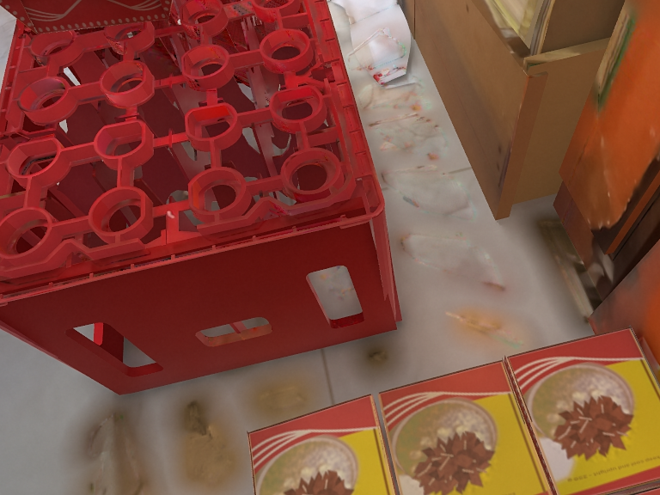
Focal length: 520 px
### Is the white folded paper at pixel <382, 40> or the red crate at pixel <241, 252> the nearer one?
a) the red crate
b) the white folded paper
a) the red crate

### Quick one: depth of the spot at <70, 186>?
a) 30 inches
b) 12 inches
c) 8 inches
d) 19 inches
d) 19 inches

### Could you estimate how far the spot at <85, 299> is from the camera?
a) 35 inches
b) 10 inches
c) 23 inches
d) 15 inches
d) 15 inches

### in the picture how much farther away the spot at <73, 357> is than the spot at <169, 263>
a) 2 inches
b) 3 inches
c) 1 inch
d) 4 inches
d) 4 inches

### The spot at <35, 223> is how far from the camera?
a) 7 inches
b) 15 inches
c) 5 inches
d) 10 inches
b) 15 inches

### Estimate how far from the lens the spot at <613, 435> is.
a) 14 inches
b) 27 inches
a) 14 inches

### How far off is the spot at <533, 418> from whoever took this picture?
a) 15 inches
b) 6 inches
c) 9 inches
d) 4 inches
a) 15 inches

